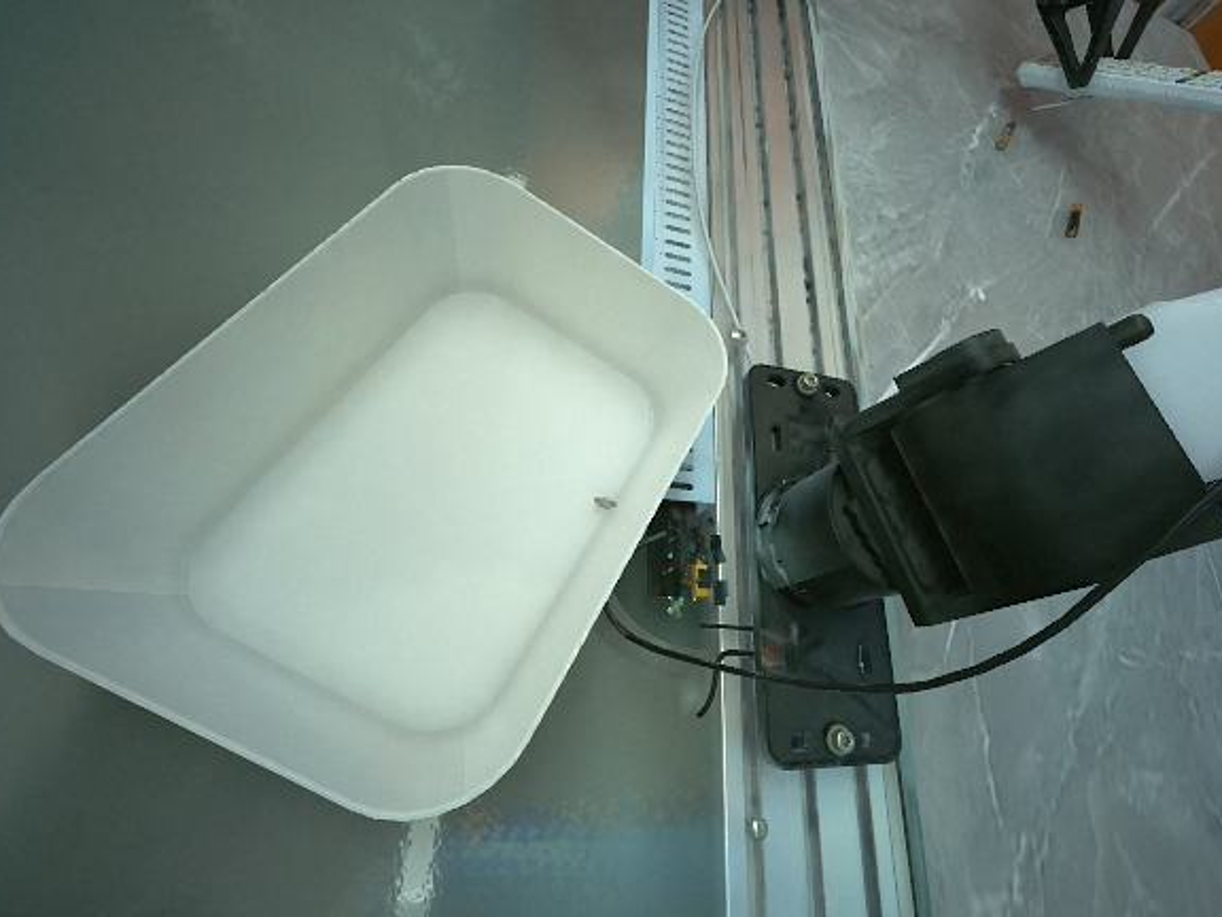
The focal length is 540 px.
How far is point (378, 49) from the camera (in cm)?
32.5
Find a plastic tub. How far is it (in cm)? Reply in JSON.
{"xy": [399, 459], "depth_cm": 24.8}
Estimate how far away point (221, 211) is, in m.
0.262
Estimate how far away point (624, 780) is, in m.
0.236
